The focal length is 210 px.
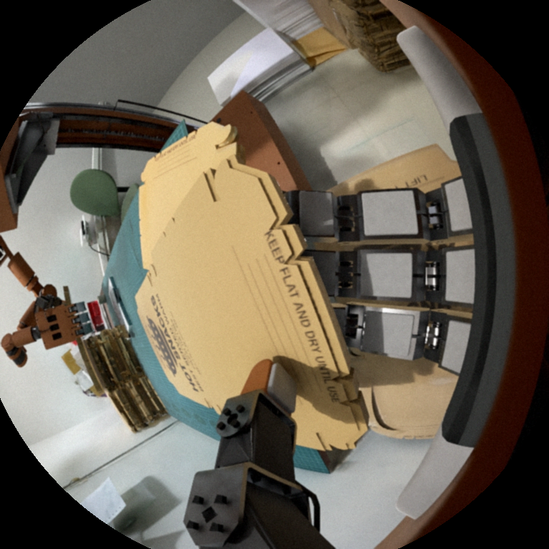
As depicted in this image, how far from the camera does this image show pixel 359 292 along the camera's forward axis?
123 mm

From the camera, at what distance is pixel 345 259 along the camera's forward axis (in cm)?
13.3

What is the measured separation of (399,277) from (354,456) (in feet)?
1.115

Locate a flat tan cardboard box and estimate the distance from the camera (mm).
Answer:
(239, 304), 132 mm

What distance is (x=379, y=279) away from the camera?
11.3 cm

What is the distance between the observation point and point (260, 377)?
0.337 ft

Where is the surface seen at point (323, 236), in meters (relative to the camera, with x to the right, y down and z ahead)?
(0.028, -0.022, 0.116)

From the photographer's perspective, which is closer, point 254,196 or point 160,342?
point 254,196

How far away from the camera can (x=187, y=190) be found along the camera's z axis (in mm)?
206

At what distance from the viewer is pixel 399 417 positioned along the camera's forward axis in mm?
213

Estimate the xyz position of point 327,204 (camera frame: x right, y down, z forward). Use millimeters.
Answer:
(31, -41, 114)

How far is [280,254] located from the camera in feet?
0.335

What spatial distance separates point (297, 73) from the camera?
75.4 centimetres

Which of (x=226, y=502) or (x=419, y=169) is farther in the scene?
(x=419, y=169)

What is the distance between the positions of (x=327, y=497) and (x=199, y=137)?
507mm

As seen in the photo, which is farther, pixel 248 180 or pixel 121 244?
pixel 121 244

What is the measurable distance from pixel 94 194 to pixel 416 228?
140.1 centimetres

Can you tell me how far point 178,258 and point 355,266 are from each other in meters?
0.145
